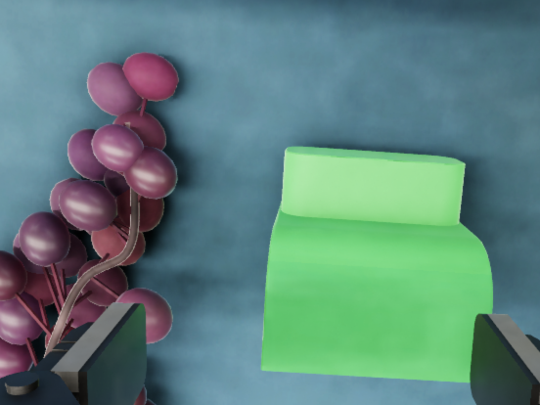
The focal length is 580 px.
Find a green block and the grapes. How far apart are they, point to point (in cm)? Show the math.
Green block: at (370, 232), depth ≈ 17.4 cm
Grapes: at (141, 180), depth ≈ 19.3 cm
Offset in the image plane ≈ 7.6 cm
Depth offset = 19.3 - 17.4 = 1.9 cm
Straight-line distance = √(offset in the image plane² + depth offset²) = √(7.6² + 1.9²) = 7.8 cm
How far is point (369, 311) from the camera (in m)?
0.159
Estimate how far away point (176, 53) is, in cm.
21.0
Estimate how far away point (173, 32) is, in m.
0.209
